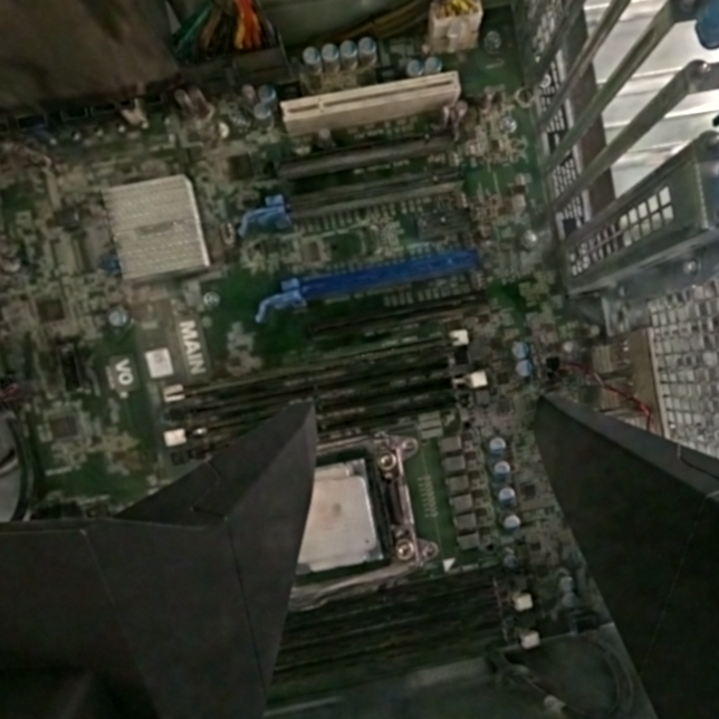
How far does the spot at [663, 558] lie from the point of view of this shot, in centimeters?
The spot at [663, 558] sits about 6.4cm away.

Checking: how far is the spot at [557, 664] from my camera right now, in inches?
It's about 8.5in away.

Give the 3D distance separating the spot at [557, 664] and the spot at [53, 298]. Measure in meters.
Around 0.310m, point to point.

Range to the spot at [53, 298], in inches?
Approximately 10.1in.

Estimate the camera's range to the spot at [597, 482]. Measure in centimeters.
Close to 8.0cm.

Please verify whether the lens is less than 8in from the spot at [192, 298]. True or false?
False.

